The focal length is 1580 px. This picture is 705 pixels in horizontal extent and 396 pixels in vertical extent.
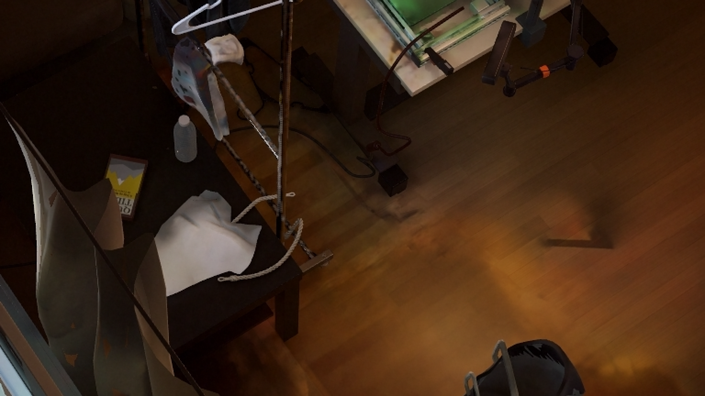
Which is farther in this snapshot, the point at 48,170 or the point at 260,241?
the point at 260,241

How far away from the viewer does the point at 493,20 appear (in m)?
4.362

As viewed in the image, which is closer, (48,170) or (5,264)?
(48,170)

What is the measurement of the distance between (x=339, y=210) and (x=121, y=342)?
2.408 meters

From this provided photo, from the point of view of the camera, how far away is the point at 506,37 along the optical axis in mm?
3668

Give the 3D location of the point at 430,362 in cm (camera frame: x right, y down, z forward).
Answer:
(23.2, 48.8, 467.6)

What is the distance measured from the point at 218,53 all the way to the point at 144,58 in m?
0.553

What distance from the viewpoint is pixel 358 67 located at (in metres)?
4.593

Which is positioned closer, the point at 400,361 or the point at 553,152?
the point at 400,361

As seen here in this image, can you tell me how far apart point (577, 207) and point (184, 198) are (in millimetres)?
1302

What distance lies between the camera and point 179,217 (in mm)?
4293

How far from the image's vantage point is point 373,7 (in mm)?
4351

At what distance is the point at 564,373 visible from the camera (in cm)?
435.6

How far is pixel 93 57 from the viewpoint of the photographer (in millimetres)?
4544

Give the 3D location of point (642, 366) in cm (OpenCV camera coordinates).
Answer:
(86.4, 50.3, 471.4)

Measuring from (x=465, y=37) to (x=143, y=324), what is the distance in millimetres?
2237

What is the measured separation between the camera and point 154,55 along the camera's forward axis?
16.402 feet
